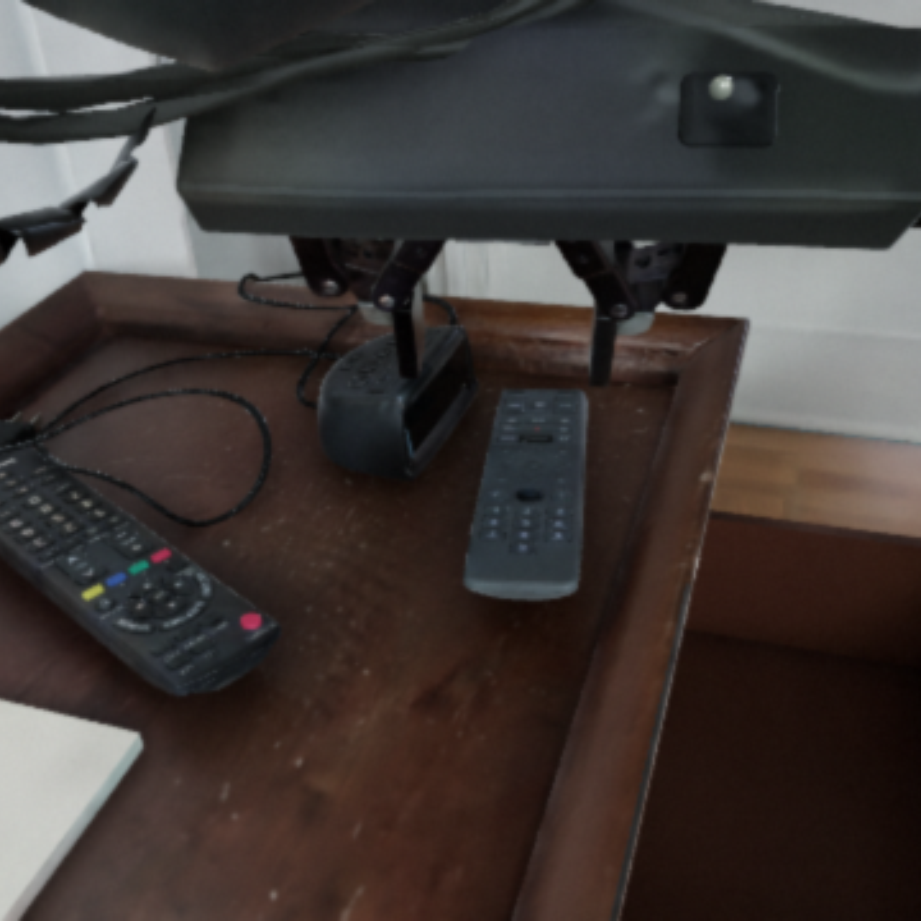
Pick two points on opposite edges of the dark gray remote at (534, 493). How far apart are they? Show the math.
True size ≈ 4.5 cm
Endpoints: (478, 491), (582, 495)
Size in pixels = √((582 − 478)² + (495 − 491)²) = 104 px
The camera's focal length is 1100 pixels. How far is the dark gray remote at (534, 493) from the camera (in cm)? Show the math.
Depth = focal length × true size ÷ size in pixels = 1100 × 4.5 ÷ 104 = 47.6 cm
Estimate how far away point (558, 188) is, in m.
0.204
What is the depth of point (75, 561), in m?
0.459
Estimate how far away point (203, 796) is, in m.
0.381
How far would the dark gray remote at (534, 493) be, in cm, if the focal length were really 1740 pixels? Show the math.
Depth = focal length × true size ÷ size in pixels = 1740 × 4.5 ÷ 104 = 75.3 cm
